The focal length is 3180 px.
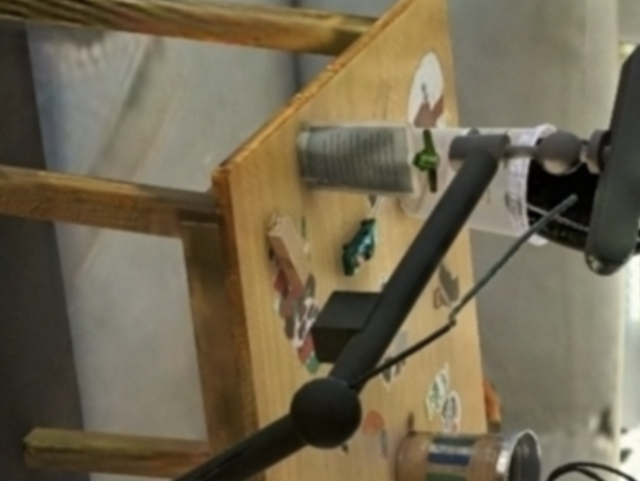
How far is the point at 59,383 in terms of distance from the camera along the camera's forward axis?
3.60m

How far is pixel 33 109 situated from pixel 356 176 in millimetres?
743

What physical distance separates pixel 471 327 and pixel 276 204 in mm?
512

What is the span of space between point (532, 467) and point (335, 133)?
482 millimetres

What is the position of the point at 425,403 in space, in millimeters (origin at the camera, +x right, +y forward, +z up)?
(106, 3176, -162)

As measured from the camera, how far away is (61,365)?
3.60 m

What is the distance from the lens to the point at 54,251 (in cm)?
356.2

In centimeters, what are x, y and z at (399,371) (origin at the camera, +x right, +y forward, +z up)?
(7.8, 310.7, -12.8)

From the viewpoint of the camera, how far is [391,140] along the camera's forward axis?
2816mm

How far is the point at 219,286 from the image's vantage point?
280.5 centimetres

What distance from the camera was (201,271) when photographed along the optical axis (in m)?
2.81

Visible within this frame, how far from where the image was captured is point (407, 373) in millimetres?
3127

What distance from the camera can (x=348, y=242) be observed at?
2970 millimetres

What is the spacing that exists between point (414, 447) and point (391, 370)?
0.271 ft

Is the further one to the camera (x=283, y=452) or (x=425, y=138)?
(x=425, y=138)

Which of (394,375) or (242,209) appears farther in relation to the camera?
(394,375)

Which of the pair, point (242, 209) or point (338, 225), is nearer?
point (242, 209)
